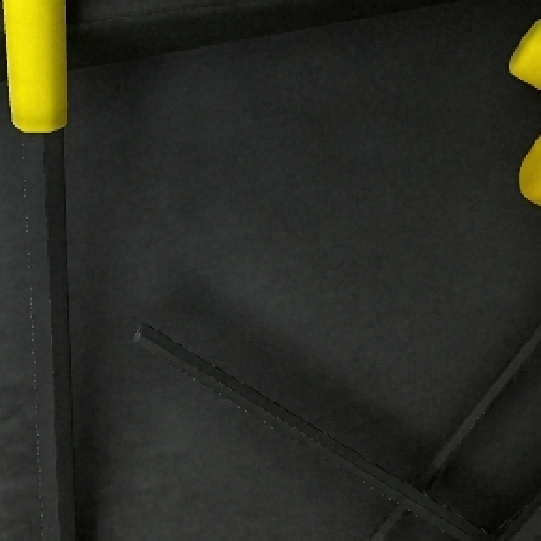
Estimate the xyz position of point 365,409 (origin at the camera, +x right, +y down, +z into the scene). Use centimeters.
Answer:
(2.2, 3.2, 26.7)

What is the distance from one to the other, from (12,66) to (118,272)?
0.224 feet

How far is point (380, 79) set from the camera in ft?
0.806

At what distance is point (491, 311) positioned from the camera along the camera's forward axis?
10.12 inches

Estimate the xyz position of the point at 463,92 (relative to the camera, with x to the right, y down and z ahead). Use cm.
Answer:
(4.1, -3.8, 24.4)

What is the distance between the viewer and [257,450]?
0.896 feet

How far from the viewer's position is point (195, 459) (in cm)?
27.6

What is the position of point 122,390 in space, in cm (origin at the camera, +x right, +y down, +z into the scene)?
(-3.6, 2.9, 27.3)

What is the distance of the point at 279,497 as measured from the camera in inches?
10.85

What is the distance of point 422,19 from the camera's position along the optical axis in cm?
24.1

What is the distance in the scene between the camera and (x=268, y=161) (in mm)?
253

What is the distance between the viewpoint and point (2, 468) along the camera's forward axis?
283mm

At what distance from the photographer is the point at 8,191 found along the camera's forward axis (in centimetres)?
26.3
